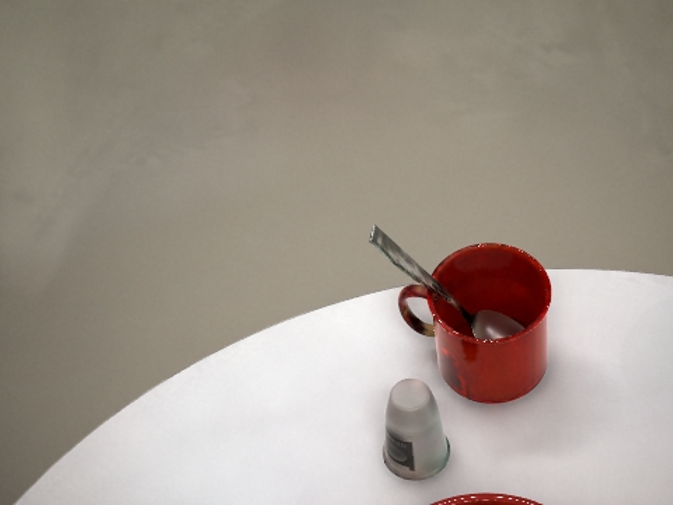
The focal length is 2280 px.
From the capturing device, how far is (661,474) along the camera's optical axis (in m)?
1.559

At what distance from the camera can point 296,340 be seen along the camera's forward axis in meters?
1.658

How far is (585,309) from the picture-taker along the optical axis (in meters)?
1.652

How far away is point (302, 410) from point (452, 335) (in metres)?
0.131

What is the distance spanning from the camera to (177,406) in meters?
1.630

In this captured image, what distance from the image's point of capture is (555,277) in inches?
65.88

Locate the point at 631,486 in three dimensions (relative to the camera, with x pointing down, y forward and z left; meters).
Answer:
(0.159, 1.555, -0.202)

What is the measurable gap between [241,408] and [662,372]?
30.0 centimetres

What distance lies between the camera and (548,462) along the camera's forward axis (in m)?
1.573

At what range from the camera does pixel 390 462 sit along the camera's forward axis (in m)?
1.576

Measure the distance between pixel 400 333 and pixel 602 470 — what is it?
187 millimetres

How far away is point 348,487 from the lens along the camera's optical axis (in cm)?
157.4

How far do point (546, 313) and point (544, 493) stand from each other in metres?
0.123

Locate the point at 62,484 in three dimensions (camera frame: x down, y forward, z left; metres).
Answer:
(0.162, 1.597, 0.192)
